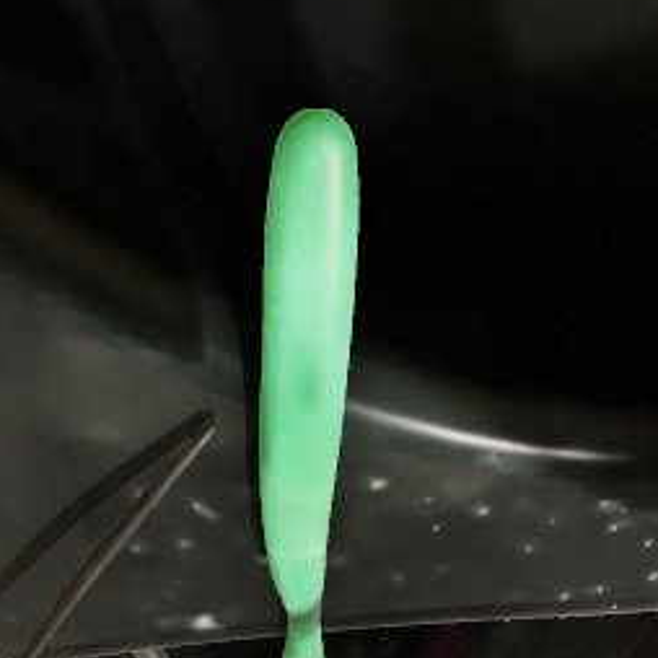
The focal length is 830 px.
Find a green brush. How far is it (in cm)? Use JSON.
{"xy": [312, 161], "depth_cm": 11.6}
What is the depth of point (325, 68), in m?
0.219
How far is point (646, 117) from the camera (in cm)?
23.8
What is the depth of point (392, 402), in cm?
15.1
